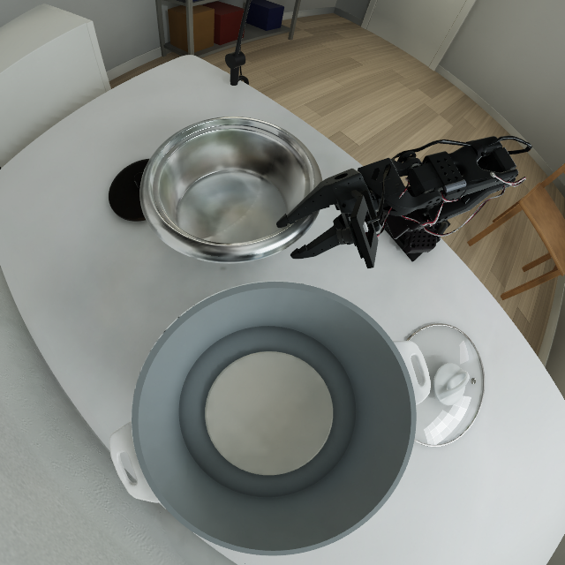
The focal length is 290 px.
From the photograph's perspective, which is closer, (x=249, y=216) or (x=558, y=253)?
(x=249, y=216)

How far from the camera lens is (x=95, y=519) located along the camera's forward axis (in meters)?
0.16

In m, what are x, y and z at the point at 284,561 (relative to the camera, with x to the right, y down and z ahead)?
(0.003, 0.378, 0.272)

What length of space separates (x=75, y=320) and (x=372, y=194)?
1.355 ft

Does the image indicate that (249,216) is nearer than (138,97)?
Yes

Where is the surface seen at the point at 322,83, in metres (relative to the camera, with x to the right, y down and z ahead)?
(0.281, -1.394, 1.719)

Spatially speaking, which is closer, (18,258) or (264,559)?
(264,559)

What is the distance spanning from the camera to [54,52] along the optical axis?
17.46 inches

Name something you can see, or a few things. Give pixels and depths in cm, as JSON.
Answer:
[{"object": "rice cooker", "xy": [327, 387], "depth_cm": 28.1}, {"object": "metal pot", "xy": [249, 162], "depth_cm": 42.9}]

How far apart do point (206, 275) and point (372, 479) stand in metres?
0.31

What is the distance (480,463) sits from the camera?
1.146 ft

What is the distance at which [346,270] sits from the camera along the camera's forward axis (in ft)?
1.39

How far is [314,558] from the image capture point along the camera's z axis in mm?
277

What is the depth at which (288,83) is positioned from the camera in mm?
1661

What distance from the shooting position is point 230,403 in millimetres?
262

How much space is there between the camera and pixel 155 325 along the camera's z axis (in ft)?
1.17

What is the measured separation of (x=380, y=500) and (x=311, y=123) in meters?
1.76

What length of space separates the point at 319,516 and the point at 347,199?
0.960 ft
